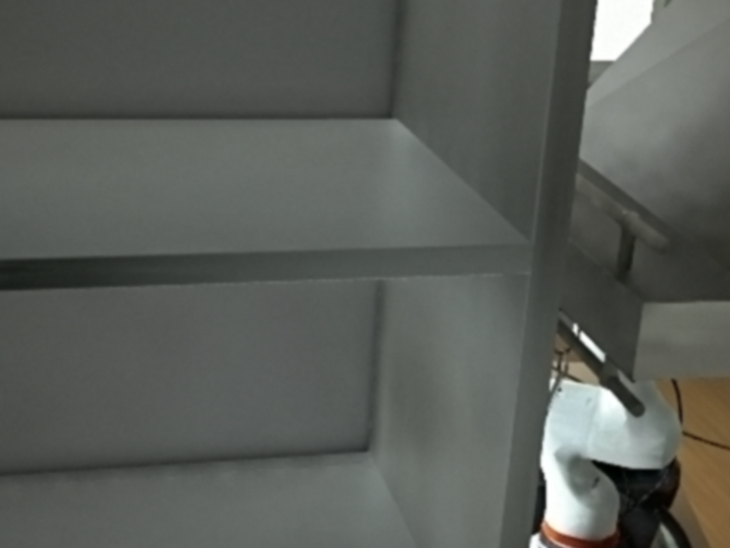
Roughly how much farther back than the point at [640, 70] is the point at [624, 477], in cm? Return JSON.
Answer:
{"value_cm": 118.3}
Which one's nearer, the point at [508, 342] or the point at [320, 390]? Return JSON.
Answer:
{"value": "point at [508, 342]"}
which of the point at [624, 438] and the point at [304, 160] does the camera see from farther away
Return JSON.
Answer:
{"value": "point at [624, 438]"}
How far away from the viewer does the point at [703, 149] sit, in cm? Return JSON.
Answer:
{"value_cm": 87.3}
